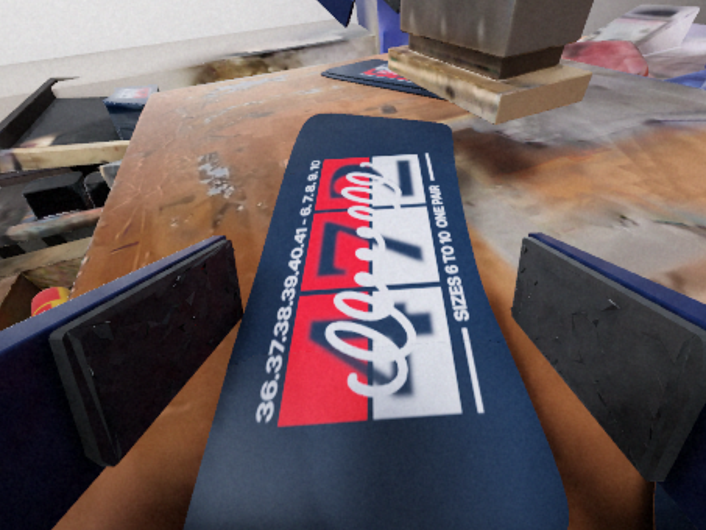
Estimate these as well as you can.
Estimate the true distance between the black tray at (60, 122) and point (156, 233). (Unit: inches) 42.2
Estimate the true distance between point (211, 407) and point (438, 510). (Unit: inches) 3.0
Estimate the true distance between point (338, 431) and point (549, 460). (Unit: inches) 1.9
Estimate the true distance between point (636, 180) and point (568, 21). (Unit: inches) 4.1
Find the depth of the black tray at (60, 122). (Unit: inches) 34.9
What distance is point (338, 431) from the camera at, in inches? 3.0
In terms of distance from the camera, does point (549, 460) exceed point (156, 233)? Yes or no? No
